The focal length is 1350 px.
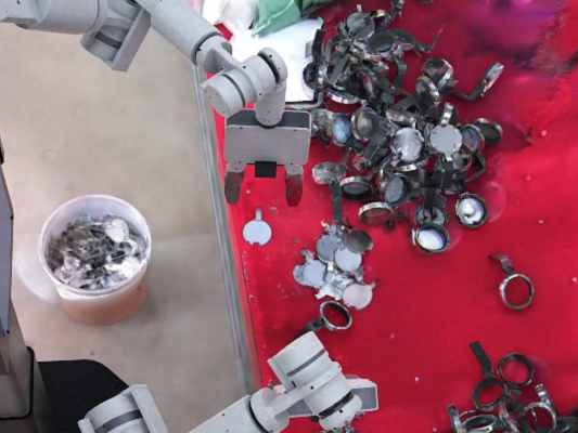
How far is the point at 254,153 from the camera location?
8.143 ft

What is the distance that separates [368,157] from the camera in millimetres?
2694

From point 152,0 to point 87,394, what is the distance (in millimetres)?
1028

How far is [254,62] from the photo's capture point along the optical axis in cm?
223.5

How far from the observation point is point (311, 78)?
2.847 meters

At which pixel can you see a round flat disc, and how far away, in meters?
(257, 227), 2.683 meters

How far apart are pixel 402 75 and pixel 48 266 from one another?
961mm

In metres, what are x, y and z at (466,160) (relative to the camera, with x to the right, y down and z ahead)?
(0.359, -0.113, 2.729)

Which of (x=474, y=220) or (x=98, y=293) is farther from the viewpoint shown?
(x=98, y=293)

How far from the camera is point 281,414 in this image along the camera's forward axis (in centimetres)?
193.6

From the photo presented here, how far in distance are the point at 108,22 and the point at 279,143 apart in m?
0.371

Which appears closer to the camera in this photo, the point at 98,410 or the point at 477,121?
the point at 98,410

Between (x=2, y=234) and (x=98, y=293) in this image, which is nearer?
(x=2, y=234)

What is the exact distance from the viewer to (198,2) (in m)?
2.924

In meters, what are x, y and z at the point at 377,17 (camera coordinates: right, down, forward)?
(0.191, -0.427, 2.902)

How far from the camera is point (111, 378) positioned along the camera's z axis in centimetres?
301.9

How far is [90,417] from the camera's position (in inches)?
79.68

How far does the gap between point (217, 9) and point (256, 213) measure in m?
0.500

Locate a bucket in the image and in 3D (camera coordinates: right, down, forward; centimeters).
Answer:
(99, 306), at (-45.2, 21.6, 323.7)
